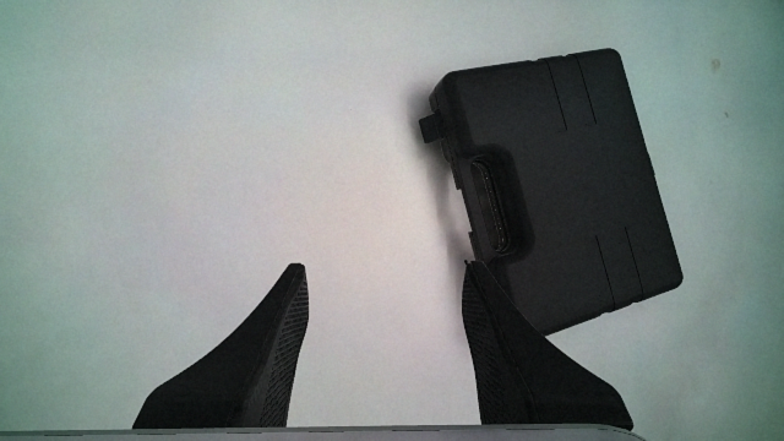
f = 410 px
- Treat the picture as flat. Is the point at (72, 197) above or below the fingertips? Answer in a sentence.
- In the picture, the point at (72, 197) is above the fingertips.
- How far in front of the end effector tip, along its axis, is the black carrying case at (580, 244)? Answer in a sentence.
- The forward distance from the fingertips along the approach axis to the black carrying case is 0.200 m.
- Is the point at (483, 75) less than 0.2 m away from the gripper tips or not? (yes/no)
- no
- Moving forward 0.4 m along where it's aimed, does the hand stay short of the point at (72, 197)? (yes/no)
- no
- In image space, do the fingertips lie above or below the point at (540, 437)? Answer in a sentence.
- The fingertips appear above the point at (540, 437) in the picture.
